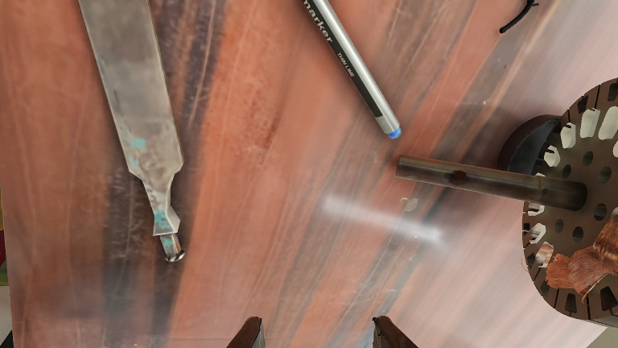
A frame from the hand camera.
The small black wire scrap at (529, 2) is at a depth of 0.163 meters.
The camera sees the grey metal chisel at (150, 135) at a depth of 0.144 meters.
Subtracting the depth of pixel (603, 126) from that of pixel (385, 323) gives -0.052 meters.
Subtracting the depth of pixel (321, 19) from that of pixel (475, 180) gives 0.033 meters.
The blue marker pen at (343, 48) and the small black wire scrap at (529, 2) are 0.115 meters apart.
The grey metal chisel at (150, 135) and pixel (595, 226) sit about 0.226 meters from each other.
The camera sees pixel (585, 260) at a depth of 0.132 meters.
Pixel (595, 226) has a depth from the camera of 0.142 meters.
